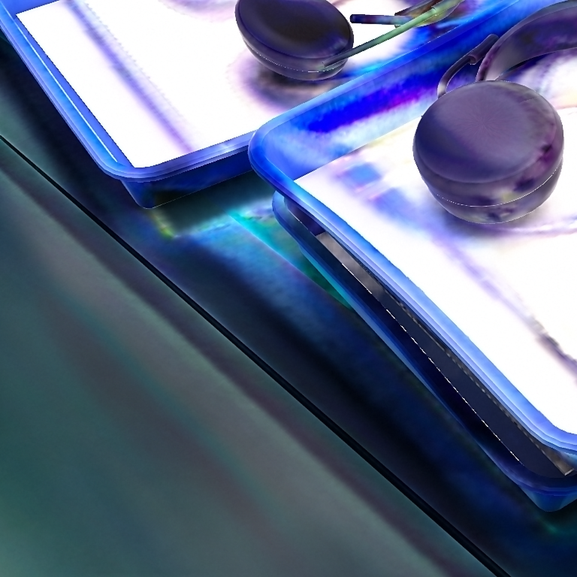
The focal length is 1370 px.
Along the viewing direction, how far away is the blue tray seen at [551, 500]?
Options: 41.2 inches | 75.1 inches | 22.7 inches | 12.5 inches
22.7 inches
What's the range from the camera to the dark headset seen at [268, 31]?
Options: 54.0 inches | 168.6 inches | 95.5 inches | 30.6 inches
30.6 inches
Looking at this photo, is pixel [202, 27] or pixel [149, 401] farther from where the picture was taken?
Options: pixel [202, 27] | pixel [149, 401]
pixel [202, 27]
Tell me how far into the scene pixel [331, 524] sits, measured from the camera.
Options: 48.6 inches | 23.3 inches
23.3 inches
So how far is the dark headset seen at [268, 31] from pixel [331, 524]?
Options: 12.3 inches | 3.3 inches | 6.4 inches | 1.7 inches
12.3 inches
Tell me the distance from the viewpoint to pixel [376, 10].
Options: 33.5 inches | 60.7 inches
33.5 inches
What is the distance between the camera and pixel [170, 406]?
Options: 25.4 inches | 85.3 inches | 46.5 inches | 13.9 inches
25.4 inches
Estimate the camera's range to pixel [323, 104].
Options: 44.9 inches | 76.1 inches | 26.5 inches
26.5 inches
